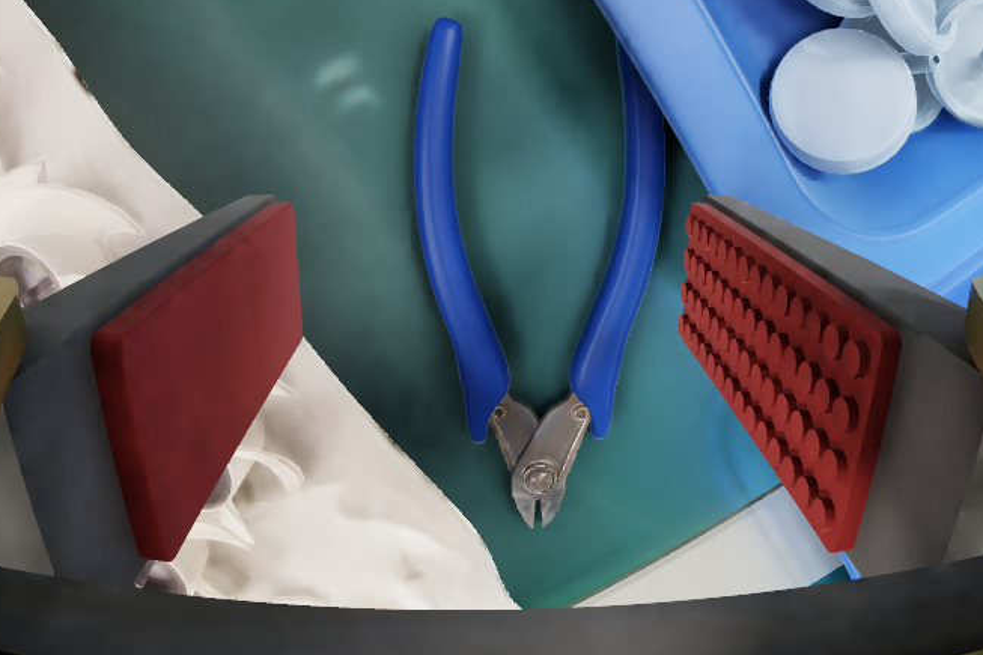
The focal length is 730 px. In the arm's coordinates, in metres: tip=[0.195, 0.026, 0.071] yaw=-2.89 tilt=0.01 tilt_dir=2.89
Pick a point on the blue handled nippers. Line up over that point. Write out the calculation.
Blue handled nippers: at (601, 339)
Where the gripper would land: (485, 203)
Error right in the picture ≈ 0.026 m
Error up in the picture ≈ -0.028 m
Picture right, in the arm's axes = (cos(yaw), sin(yaw)) = (cos(-2.89), sin(-2.89)) = (-0.969, -0.249)
Picture up, in the arm's axes = (-sin(yaw), cos(yaw)) = (0.249, -0.969)
Move = error right × picture right + error up × picture up = 0.026 × (-0.969, -0.249) + (-0.028) × (0.249, -0.969) = (-0.032, 0.021) m
New position = tip + move = (0.195, 0.026) + (-0.032, 0.021) = (0.163, 0.047) m
Distance to move = √((-0.032)² + 0.021²) = 0.038 m
Lined up already (within 0.02 m)? 0.038 ≥ 0.02, so no
